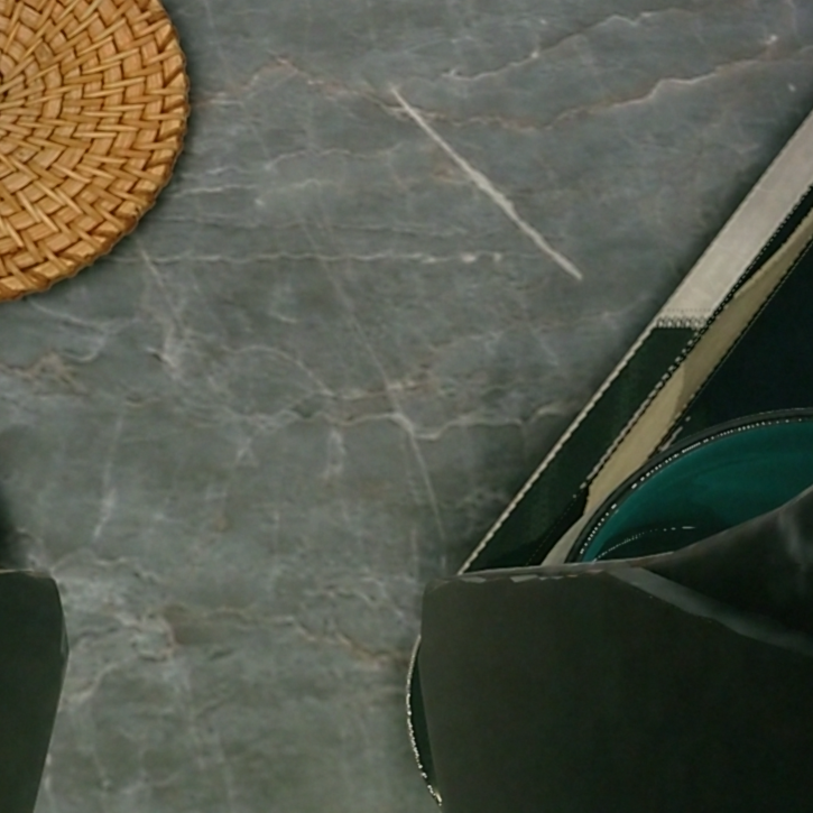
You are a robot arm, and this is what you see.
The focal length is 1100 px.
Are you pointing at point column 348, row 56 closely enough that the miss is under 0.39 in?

no

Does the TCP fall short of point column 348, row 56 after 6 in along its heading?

yes

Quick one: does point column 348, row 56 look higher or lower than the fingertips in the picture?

higher

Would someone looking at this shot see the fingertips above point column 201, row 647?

yes

